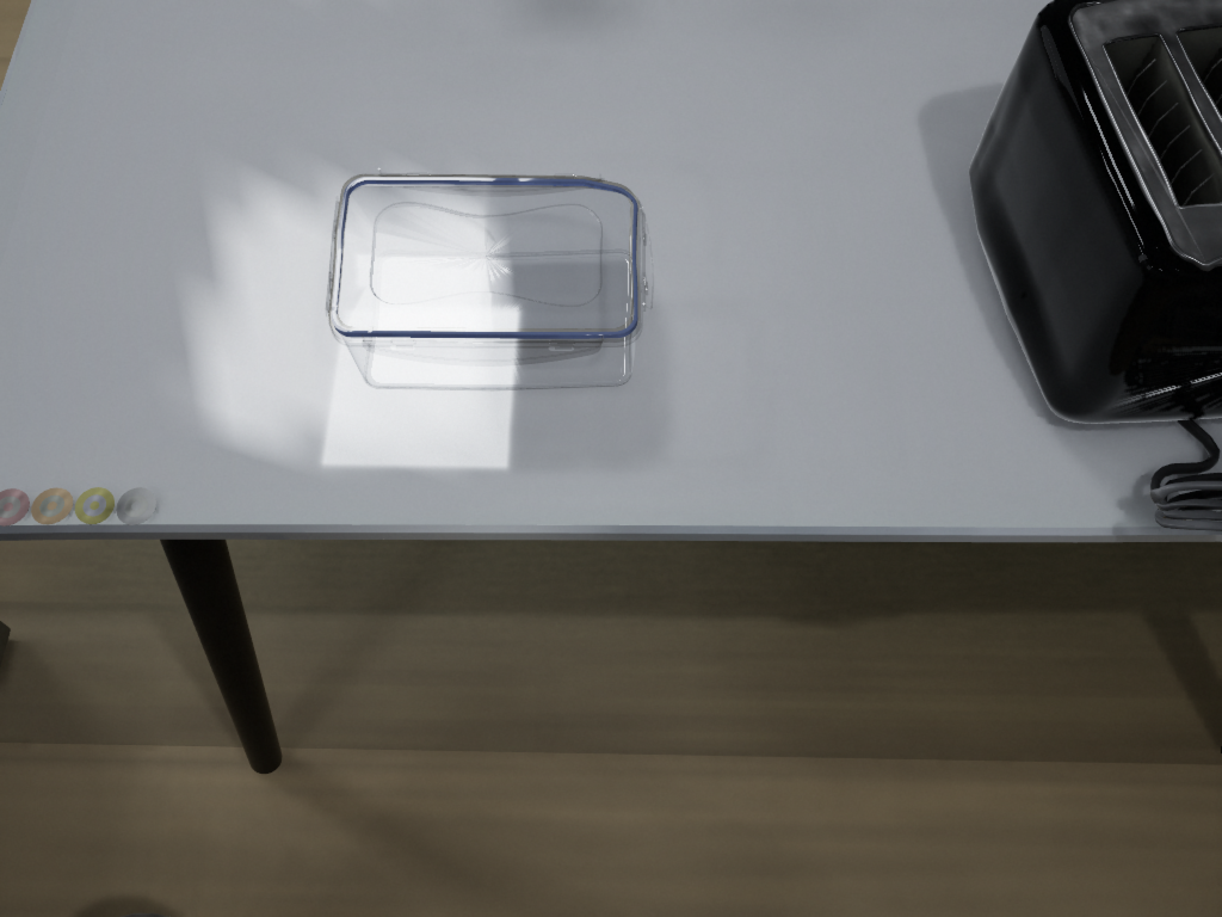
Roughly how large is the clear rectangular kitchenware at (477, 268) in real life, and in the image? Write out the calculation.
Physical size ≈ 20.5 cm
Edges: (329, 265), (653, 272)
Apparent size = √((653 - 329)² + (272 - 265)²) = 324 px
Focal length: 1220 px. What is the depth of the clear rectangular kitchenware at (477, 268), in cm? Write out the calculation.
Depth = focal length · physical size / apparent size = 1220 · 20.5 / 324 = 77.2 cm
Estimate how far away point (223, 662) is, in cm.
115.2
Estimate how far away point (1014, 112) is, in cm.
78.4
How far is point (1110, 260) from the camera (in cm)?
69.0
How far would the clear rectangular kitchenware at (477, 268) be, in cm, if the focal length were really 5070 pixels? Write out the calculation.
Depth = focal length · physical size / apparent size = 5070 · 20.5 / 324 = 320.8 cm
